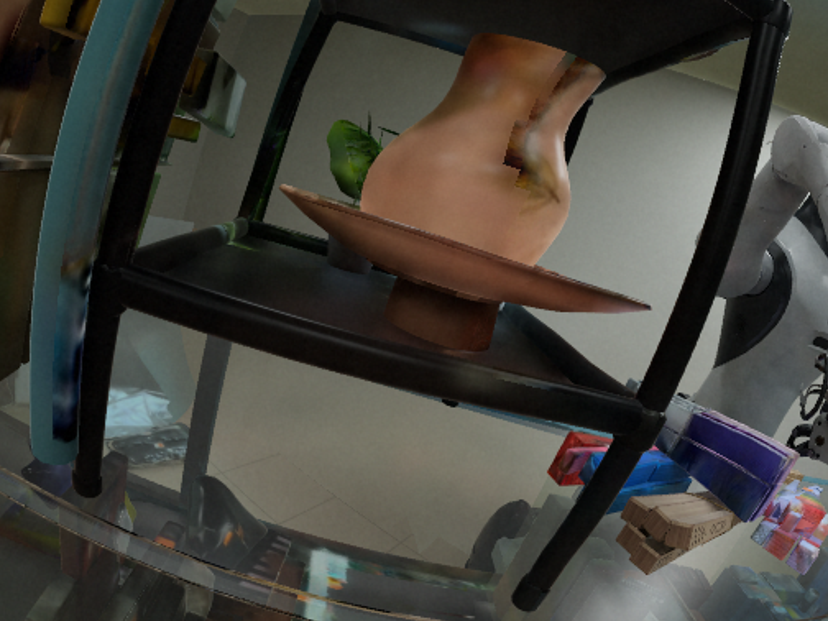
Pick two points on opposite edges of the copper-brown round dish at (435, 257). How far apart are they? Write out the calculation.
True size ≈ 16.8 cm
Endpoints: (304, 214), (602, 313)
Size in the image = √((602 − 304)² + (313 − 214)²) = 314 px
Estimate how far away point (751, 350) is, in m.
0.827
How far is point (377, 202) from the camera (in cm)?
29.2
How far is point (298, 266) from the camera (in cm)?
41.3
